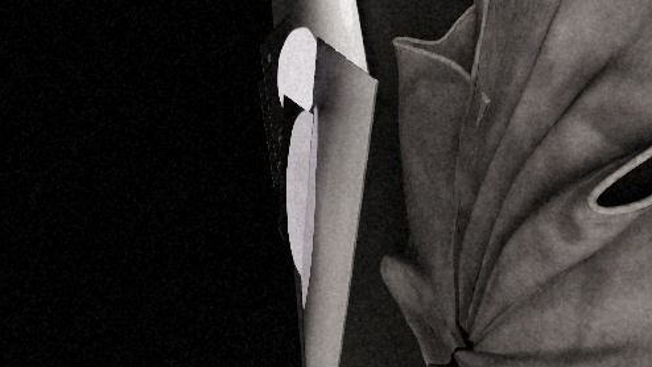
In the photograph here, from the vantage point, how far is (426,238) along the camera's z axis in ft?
0.86

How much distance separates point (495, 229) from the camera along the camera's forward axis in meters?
0.23

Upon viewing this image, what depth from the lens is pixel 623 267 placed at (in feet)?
0.60

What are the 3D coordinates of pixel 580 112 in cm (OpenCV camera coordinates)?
(10.9, -3.0, 19.2)

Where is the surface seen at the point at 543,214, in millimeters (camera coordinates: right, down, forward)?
(93, 14, 189)

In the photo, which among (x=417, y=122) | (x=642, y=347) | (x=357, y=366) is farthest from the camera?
(x=357, y=366)

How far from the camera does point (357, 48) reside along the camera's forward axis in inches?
13.20

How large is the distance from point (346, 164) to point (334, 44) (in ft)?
0.93

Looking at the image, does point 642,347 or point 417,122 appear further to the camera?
point 417,122

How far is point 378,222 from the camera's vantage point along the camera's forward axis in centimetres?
34.6

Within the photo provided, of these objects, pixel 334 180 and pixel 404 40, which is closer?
pixel 334 180

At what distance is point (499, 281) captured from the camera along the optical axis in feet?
0.72

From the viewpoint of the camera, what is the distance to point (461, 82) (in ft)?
0.77

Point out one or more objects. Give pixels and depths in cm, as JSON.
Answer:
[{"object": "packet", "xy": [327, 213], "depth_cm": 10.5}]

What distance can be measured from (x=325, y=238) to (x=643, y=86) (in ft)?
0.49

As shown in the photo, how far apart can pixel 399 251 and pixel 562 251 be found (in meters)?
0.14

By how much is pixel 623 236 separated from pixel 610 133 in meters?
0.04

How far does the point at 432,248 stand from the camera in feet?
0.85
